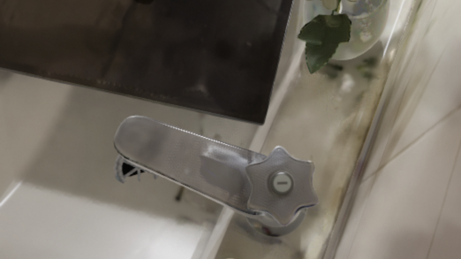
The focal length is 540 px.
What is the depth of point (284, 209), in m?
0.332
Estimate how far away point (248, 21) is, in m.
0.461
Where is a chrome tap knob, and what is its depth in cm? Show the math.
Pixel: (277, 188)
Opposite edges: (278, 145), (284, 226)
Span in pixels = √((284 - 278)² + (226 - 145)²) = 81 px
True span ≈ 5.0 cm
Depth = focal length × true span / span in pixels = 540 × 5.0 / 81 = 33.3 cm
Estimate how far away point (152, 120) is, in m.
0.380
